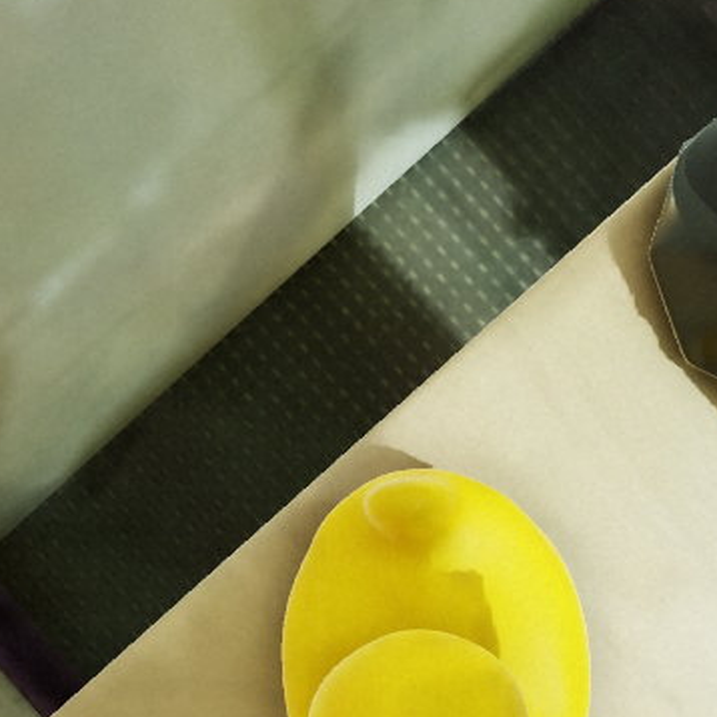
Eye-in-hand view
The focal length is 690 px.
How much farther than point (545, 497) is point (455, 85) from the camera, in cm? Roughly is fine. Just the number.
74
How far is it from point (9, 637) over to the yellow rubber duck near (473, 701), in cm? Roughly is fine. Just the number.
99
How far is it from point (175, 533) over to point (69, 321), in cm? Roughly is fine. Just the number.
36
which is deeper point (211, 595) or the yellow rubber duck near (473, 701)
point (211, 595)
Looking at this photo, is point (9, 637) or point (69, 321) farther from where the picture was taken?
point (9, 637)
